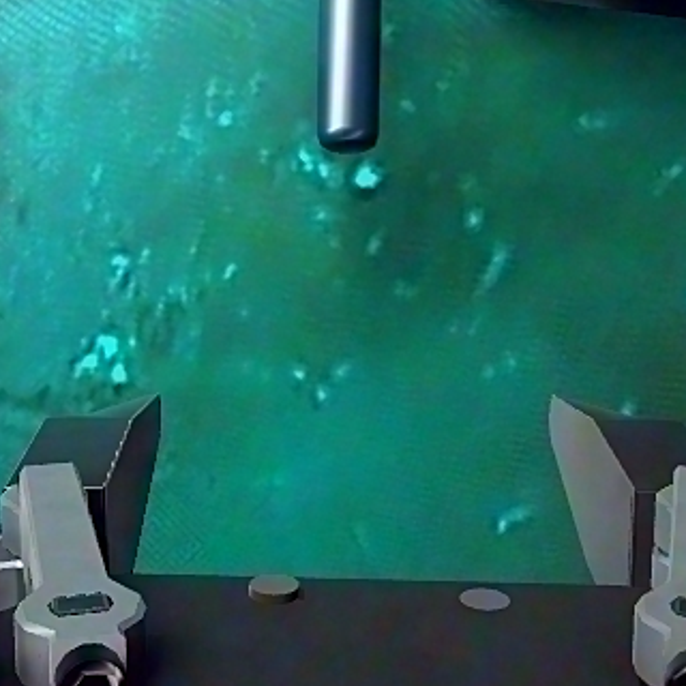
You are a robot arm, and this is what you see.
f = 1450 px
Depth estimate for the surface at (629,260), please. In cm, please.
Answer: Around 36cm.
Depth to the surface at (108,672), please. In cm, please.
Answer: Around 12cm.
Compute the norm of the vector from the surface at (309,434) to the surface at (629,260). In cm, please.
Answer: Around 9cm.
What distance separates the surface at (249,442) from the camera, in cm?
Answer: Around 36cm.
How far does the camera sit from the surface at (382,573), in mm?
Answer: Around 362mm.
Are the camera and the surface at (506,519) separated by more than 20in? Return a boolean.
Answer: False
